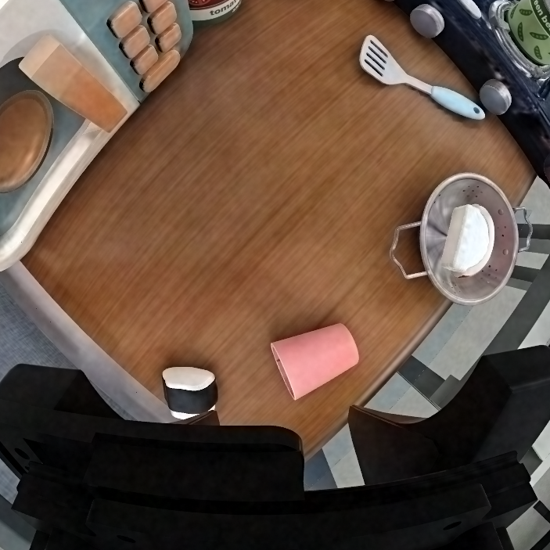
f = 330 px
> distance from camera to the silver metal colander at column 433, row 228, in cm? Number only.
23.4
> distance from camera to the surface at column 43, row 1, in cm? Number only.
7.0
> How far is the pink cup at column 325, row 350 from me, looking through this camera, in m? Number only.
0.209
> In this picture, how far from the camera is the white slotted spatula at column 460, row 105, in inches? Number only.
8.6
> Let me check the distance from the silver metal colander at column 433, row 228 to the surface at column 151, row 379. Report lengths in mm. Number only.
249
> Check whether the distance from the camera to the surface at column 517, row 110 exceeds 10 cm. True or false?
True
